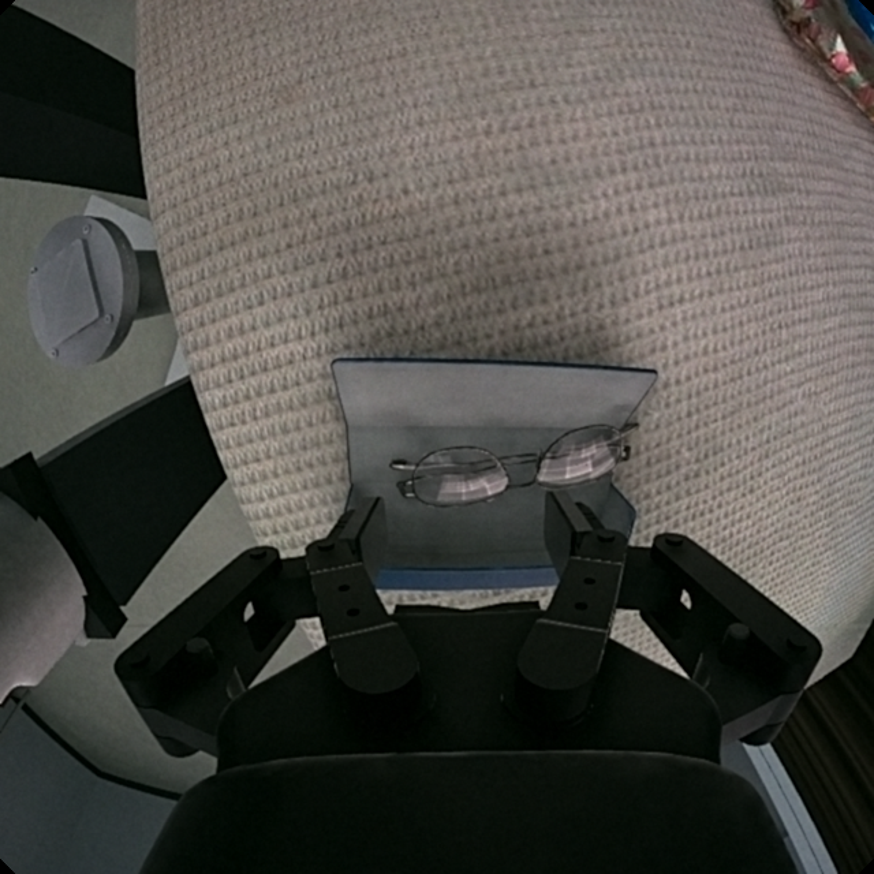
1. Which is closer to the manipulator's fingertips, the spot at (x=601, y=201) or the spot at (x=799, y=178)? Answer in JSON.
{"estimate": "spot at (x=601, y=201)"}
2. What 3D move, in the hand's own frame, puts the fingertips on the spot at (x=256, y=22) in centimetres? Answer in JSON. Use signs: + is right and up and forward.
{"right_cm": -11.2, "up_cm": 25.6, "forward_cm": 3.7}
